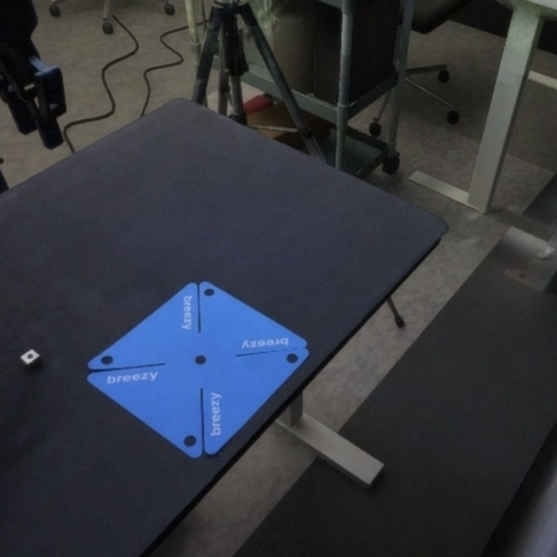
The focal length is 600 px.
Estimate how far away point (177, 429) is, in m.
0.695
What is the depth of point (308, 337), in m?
0.791
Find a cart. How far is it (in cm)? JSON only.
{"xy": [365, 158], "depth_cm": 221.7}
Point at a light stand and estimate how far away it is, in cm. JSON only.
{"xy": [232, 57], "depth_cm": 125.6}
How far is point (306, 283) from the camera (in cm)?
85.3
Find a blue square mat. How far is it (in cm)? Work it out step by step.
Location: (224, 337)
Opposite edges: (141, 420), (248, 306)
Size in pixels = √((248 - 141)² + (420 - 306)²) = 156 px
Actual size ≈ 20.8 cm
Distance = focal length · actual size / size in pixels = 600 · 20.8 / 156 = 80.0 cm
